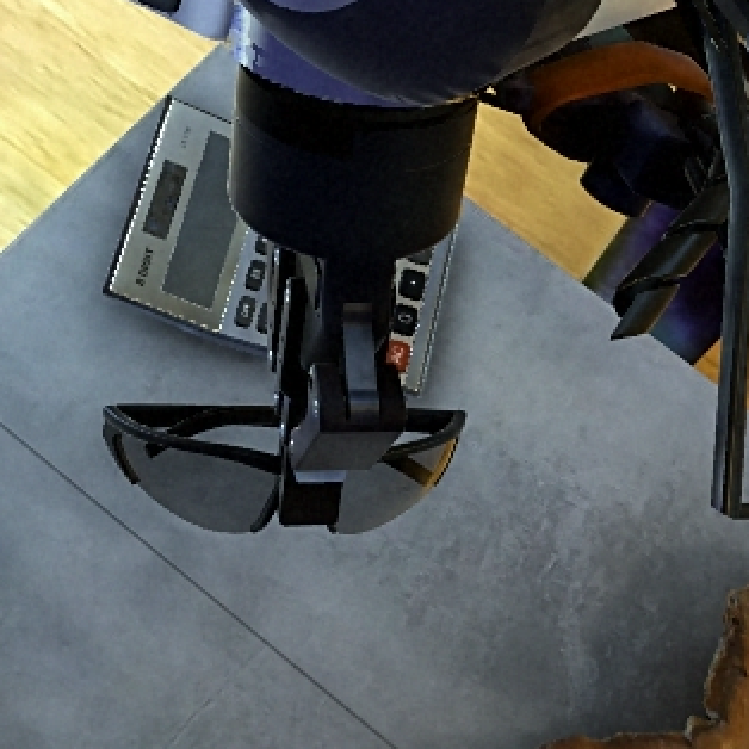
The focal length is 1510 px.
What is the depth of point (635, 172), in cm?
42.7
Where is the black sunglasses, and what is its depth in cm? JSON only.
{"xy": [177, 461], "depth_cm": 54.3}
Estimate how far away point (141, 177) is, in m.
0.65
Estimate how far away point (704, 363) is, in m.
1.55
